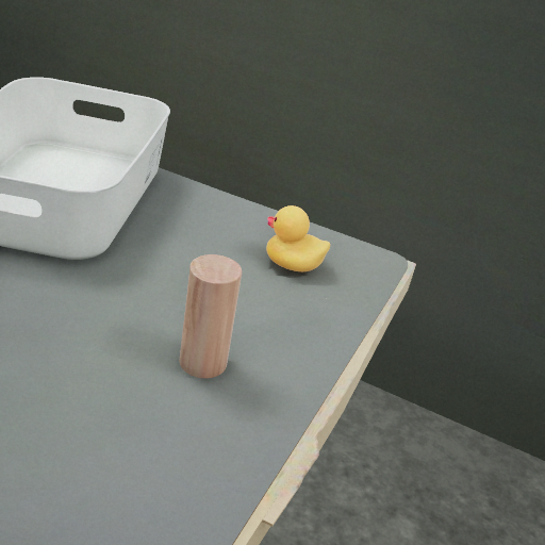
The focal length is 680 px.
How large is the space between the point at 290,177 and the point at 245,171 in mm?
122

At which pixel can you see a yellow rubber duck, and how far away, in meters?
(292, 226), 0.754 meters

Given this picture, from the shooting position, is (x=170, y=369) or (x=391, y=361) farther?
(x=391, y=361)

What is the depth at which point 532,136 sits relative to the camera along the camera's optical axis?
1364 millimetres

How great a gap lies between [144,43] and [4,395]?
128.8cm

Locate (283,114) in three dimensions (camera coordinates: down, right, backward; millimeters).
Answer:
(-366, 26, -1582)

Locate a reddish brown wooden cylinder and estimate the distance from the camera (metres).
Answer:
(199,325), 0.580 metres

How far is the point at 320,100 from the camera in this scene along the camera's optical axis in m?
1.527

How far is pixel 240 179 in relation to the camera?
5.623 ft

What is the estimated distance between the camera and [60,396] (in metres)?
0.567

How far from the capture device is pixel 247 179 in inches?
67.10

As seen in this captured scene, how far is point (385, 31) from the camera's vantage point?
1399 millimetres

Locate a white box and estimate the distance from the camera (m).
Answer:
[109,169], 0.916 m

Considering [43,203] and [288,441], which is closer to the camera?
[288,441]

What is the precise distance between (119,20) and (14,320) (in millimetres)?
1228

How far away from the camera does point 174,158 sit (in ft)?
5.822

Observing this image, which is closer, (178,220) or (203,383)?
(203,383)

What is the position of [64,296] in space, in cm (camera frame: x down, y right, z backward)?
(2.4, -20.6, -67.8)

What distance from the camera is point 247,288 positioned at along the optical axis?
74.0 cm

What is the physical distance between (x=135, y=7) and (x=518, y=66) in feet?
2.922
